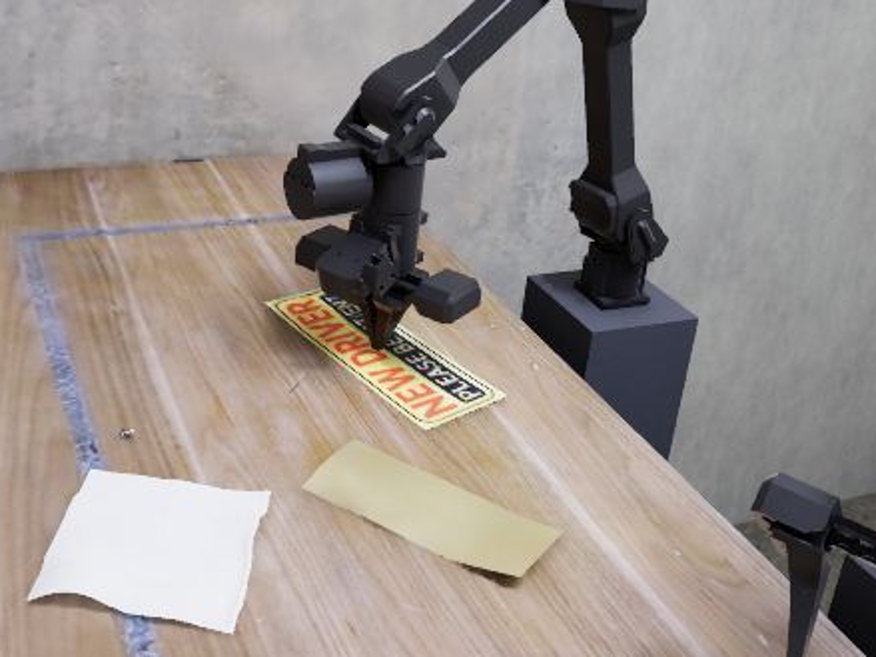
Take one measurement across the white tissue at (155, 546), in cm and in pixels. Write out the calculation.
Real size ≈ 14.5 cm
Edges: (58, 531), (251, 562)
Size in pixels = sqrt((251 - 58)^2 + (562 - 531)^2) = 195 px
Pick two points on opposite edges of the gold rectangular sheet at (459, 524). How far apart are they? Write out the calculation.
Real size ≈ 18.8 cm
Edges: (323, 464), (536, 559)
Size in pixels = sqrt((536 - 323)^2 + (559 - 464)^2) = 233 px
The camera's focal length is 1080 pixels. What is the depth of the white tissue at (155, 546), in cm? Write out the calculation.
Depth = focal length * real size / size in pixels = 1080 * 14.5 / 195 = 80.3 cm
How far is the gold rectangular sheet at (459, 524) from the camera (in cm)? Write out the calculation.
Depth = focal length * real size / size in pixels = 1080 * 18.8 / 233 = 87.1 cm
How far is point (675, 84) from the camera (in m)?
1.811
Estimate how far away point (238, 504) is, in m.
0.836
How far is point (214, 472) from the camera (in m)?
0.876
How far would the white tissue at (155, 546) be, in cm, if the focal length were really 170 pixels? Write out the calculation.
Depth = focal length * real size / size in pixels = 170 * 14.5 / 195 = 12.6 cm
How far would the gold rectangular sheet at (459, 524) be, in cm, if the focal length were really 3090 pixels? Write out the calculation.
Depth = focal length * real size / size in pixels = 3090 * 18.8 / 233 = 249.3 cm
